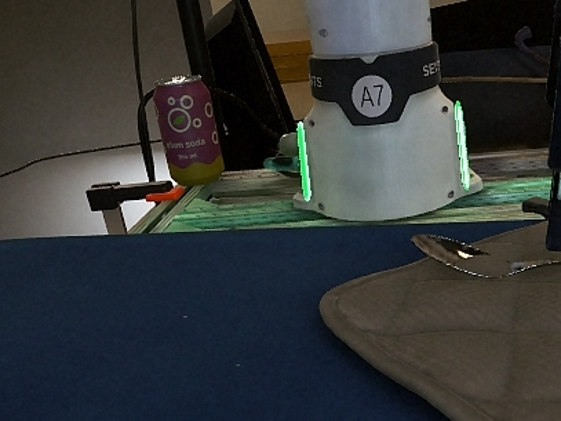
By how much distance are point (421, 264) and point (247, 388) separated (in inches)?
4.98

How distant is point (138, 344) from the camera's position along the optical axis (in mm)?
326

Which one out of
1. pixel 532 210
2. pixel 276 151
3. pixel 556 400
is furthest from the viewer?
pixel 276 151

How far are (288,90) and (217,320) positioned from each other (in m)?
1.378

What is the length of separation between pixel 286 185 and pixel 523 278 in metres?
0.503

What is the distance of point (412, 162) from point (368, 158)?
0.130ft

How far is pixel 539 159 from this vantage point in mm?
726

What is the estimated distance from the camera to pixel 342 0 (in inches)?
22.08

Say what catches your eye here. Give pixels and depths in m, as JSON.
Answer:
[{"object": "purple soda can", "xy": [186, 122], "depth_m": 0.781}, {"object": "silver spoon", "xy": [458, 250], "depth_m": 0.346}]

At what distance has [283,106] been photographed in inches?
36.63

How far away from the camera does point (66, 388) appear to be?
293 millimetres

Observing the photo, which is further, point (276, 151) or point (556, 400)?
point (276, 151)

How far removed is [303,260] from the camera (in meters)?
0.409

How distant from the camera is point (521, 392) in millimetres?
222

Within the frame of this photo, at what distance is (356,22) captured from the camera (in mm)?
563

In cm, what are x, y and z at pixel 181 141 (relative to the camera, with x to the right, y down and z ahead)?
(-10.8, -7.6, 78.8)

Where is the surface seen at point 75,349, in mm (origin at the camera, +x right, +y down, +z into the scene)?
(-95, 66, 329)
